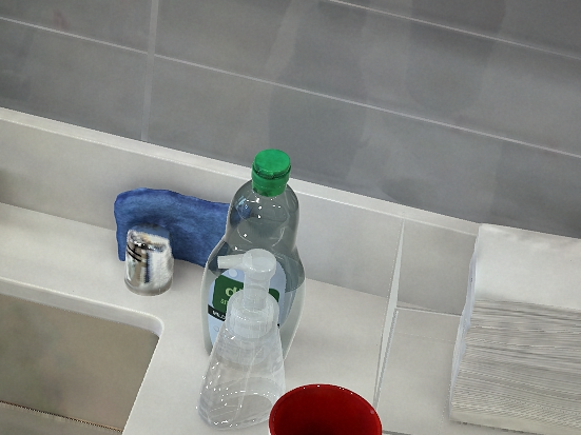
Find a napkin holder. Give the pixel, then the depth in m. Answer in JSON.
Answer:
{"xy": [421, 270], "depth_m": 2.170}

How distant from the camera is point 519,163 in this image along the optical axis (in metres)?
2.14

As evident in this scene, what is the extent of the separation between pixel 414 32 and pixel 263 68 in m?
0.14

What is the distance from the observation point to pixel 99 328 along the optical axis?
225.2cm

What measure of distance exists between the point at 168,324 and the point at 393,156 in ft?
0.81

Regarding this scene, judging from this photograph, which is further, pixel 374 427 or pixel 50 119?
pixel 50 119

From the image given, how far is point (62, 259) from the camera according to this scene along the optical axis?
2260mm

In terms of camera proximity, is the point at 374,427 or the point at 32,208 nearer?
the point at 374,427

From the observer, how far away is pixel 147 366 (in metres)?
2.27

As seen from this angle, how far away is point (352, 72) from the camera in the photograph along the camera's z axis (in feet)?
6.95

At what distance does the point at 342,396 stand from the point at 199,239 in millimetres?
269

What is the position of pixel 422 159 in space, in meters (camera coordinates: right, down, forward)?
(0.111, -0.049, 2.164)

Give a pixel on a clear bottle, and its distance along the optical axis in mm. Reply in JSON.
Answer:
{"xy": [232, 392], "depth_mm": 2100}

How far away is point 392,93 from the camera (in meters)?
2.12

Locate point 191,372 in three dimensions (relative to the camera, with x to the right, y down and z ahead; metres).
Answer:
(-0.084, 0.132, 2.182)

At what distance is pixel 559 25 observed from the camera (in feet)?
6.67

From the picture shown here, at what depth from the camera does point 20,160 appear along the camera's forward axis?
2.26m

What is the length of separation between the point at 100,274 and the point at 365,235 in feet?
0.77
